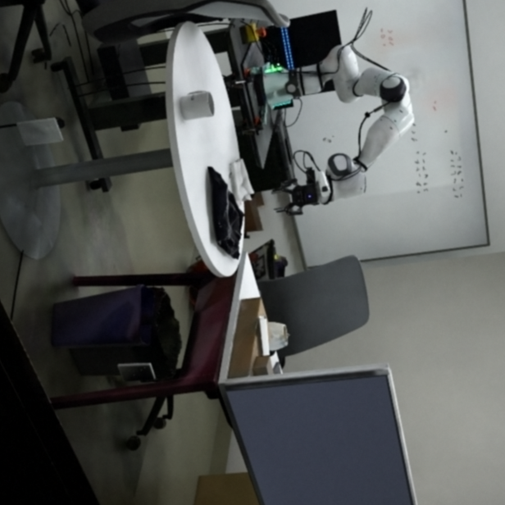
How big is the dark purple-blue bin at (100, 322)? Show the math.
Actual span ≈ 38.8 cm
Edges: (52, 317), (152, 315)
Span in pixels = sqrt((152 - 52)^2 + (317 - 315)^2) = 100 px
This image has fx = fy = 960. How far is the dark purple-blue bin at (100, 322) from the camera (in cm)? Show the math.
Depth = focal length * actual span / span in pixels = 960 * 38.8 / 100 = 372.5 cm
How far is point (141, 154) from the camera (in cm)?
352.2
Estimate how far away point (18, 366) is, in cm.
330.2
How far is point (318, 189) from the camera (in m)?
3.53
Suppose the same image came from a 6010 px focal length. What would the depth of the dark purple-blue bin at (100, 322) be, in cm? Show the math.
Depth = focal length * actual span / span in pixels = 6010 * 38.8 / 100 = 2331.9 cm
